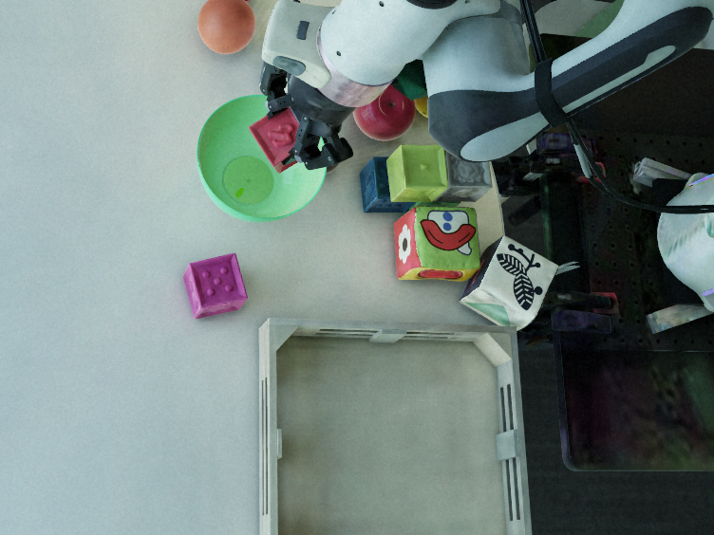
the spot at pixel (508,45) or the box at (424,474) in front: The spot at pixel (508,45).
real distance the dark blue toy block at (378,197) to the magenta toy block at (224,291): 0.2 meters.
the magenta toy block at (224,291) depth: 1.3 meters.
